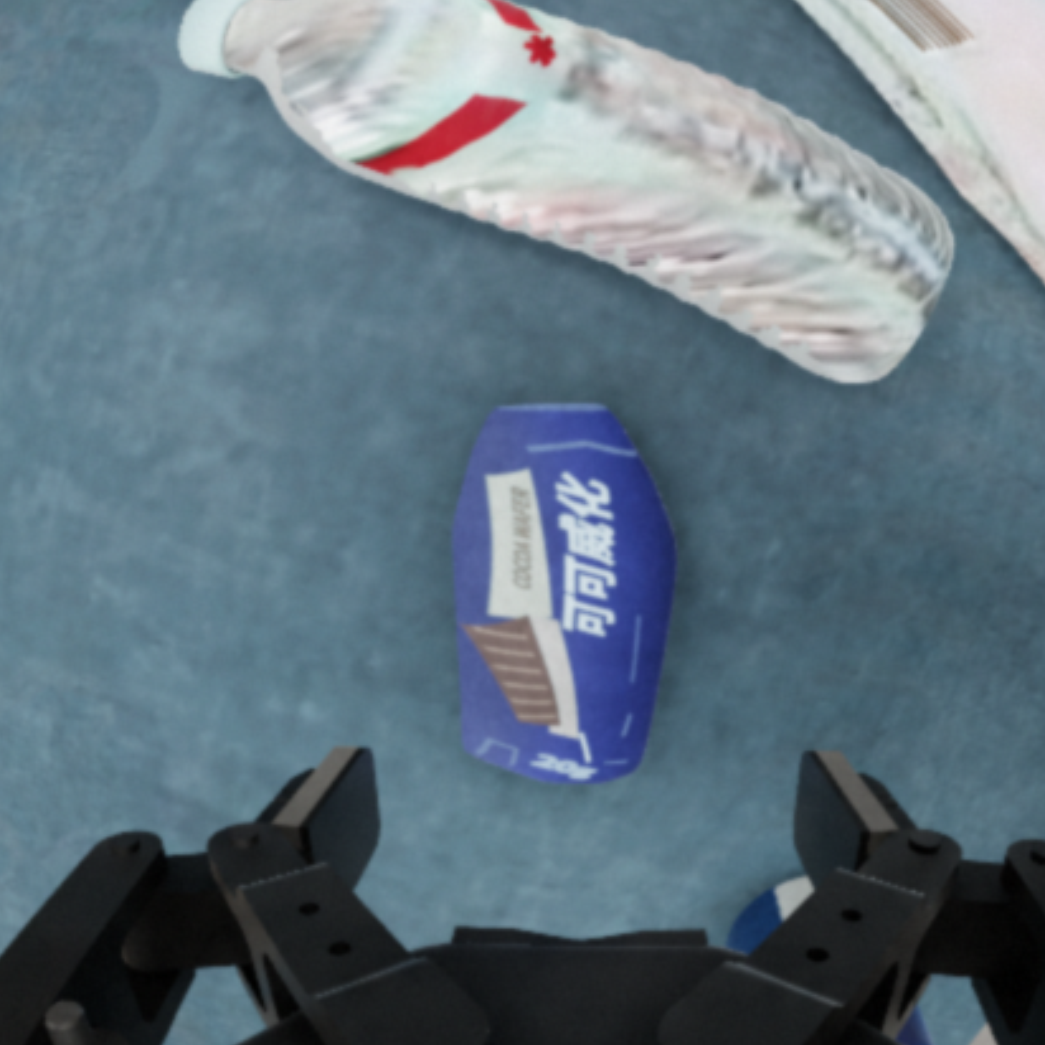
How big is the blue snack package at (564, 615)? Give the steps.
Physical span ≈ 12.1 cm
Endpoints: (564, 403), (564, 783)
Span in pixels = 783 - 403 = 380 px
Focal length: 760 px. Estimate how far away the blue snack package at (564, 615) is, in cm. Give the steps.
Depth = focal length × physical span / span in pixels = 760 × 12.1 / 380 = 24.2 cm
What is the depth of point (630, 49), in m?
0.153
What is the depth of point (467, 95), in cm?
15.1
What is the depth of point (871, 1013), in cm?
8.4
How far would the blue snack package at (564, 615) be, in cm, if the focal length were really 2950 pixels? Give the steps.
Depth = focal length × physical span / span in pixels = 2950 × 12.1 / 380 = 93.9 cm
